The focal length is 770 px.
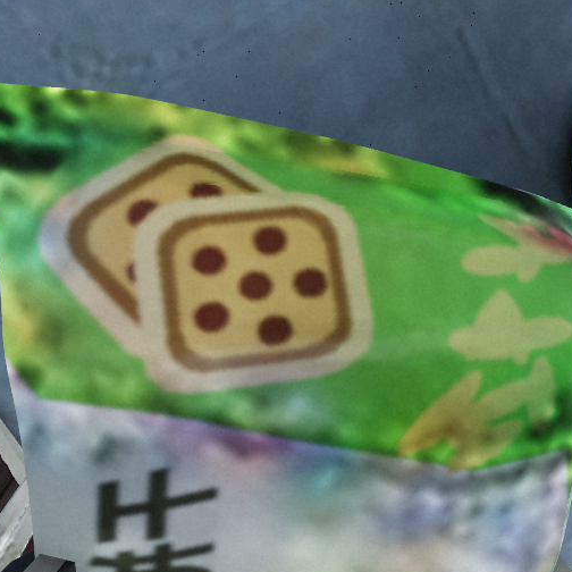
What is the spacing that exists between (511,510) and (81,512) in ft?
0.21

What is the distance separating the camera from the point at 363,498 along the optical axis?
0.11 m

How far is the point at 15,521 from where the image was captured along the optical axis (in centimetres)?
99.6

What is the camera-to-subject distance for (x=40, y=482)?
0.12 metres

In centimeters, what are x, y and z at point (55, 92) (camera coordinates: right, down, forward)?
(-3.3, -2.8, 11.4)

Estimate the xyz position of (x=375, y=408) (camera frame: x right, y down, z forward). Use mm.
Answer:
(12, 17, 104)

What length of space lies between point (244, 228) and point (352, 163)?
2.2 centimetres

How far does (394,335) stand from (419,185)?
27 mm

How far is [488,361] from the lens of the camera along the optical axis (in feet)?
0.34

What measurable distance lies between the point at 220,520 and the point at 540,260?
0.195 ft

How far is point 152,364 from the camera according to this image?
103 millimetres

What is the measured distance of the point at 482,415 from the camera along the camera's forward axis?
0.349ft

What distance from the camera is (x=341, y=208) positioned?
10.6 centimetres

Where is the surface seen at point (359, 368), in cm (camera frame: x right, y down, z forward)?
(1.0, 1.1, 10.2)

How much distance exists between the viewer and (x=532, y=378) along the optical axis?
0.348ft

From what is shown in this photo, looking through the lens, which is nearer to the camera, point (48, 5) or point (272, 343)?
point (272, 343)

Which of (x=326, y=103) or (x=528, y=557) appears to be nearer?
(x=528, y=557)

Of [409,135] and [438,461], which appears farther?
[409,135]

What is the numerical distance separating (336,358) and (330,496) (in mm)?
22

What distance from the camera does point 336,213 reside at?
0.10 m
